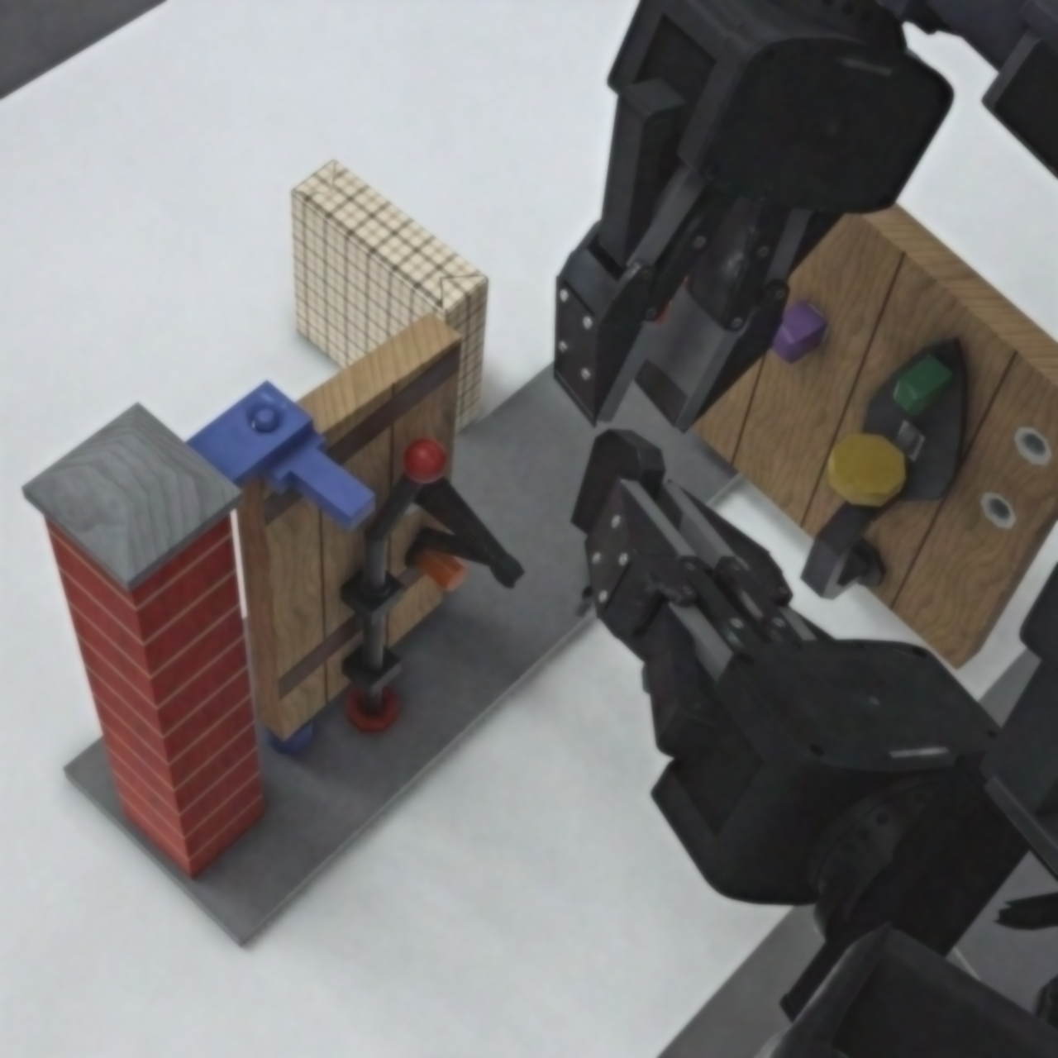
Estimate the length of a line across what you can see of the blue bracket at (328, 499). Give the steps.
Physical size ~ 3.3 cm
Edge pixels: (286, 452), (354, 528)
Apparent size = sqrt((354 - 286)**2 + (528 - 452)**2) = 102 px
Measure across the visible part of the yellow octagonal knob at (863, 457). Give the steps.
Physical size ~ 2.9 cm
Edge pixels: (834, 447), (904, 471)
Apparent size = sqrt((904 - 834)**2 + (471 - 447)**2) = 74 px
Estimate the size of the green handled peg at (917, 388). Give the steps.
Physical size ~ 2.2 cm
Edge pixels: (898, 404), (945, 367)
Apparent size = sqrt((945 - 898)**2 + (404 - 367)**2) = 60 px
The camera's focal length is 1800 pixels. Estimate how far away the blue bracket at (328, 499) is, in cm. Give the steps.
Depth = focal length * physical size / apparent size = 1800 * 3.3 / 102 = 58.2 cm
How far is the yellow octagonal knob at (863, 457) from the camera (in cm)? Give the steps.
Depth = focal length * physical size / apparent size = 1800 * 2.9 / 74 = 70.5 cm
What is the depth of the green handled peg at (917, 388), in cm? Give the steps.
Depth = focal length * physical size / apparent size = 1800 * 2.2 / 60 = 66.0 cm
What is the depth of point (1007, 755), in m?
0.43
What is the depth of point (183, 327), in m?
0.90
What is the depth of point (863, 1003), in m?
0.40
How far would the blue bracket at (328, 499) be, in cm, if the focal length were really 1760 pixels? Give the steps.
Depth = focal length * physical size / apparent size = 1760 * 3.3 / 102 = 56.9 cm
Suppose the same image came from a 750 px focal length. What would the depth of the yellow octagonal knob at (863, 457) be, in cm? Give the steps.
Depth = focal length * physical size / apparent size = 750 * 2.9 / 74 = 29.4 cm
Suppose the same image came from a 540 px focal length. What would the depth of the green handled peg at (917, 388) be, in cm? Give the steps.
Depth = focal length * physical size / apparent size = 540 * 2.2 / 60 = 19.8 cm
